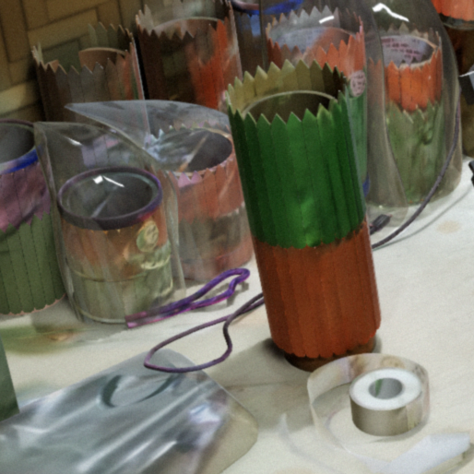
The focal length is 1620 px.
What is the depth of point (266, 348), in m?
1.448
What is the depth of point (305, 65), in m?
1.343
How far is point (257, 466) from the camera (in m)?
1.310
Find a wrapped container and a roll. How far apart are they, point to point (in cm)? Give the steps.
Wrapped container: pixel (109, 257), depth ≈ 143.3 cm
Roll: pixel (385, 395), depth ≈ 136.5 cm
Gap in the image plane ≈ 27.4 cm
Depth gap = 143.3 - 136.5 = 6.8 cm
Straight-line distance = sqrt(gap in the image plane^2 + depth gap^2) = sqrt(27.4^2 + 6.8^2) = 28.2 cm
